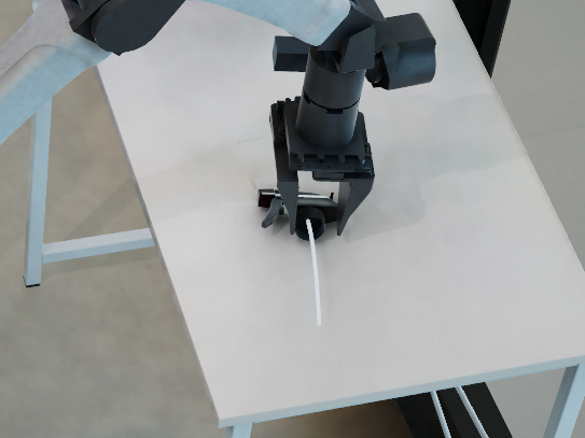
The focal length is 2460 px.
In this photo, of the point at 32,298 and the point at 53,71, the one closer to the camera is the point at 53,71.
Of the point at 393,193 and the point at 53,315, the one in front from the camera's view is the point at 393,193.
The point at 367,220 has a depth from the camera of 8.2ft.
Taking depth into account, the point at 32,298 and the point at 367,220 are 3.1ft apart.
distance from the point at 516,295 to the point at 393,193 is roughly 0.6ft
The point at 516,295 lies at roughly 8.1ft from the camera.
